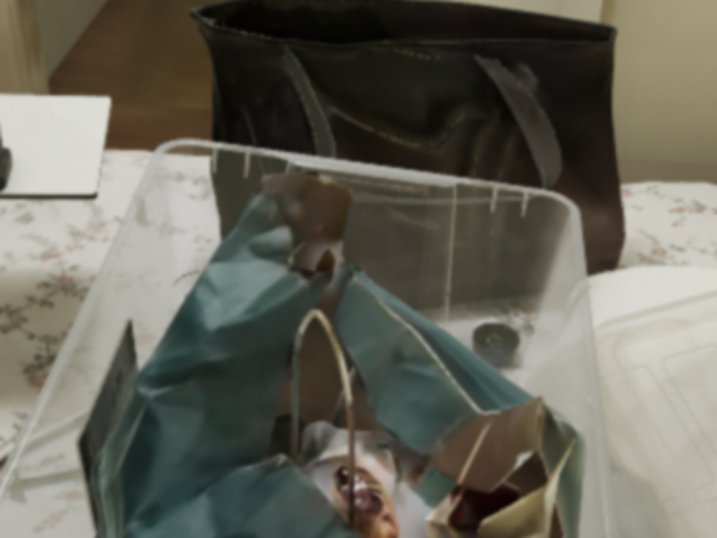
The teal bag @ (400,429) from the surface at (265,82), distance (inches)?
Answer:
Approximately 23.2 in.
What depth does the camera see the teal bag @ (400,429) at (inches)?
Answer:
Approximately 29.8 in.
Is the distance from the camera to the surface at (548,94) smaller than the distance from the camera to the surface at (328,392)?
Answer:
No.
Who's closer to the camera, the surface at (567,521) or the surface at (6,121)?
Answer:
The surface at (567,521).
